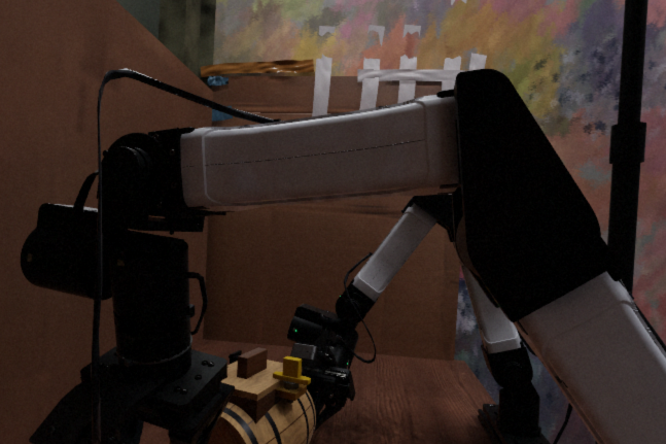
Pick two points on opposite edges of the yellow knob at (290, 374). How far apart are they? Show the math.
True size: about 3.7 cm
Endpoints: (283, 359), (297, 389)
Apparent size = sqrt((297 - 283)^2 + (389 - 359)^2) = 33 px
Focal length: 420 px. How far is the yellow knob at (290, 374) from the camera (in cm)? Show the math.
Distance from the camera = focal length * true size / apparent size = 420 * 3.7 / 33 = 47.1 cm
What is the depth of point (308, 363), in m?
0.669
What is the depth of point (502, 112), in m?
0.218
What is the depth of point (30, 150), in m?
0.617
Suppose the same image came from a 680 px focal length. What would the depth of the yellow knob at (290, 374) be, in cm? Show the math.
Distance from the camera = focal length * true size / apparent size = 680 * 3.7 / 33 = 76.2 cm
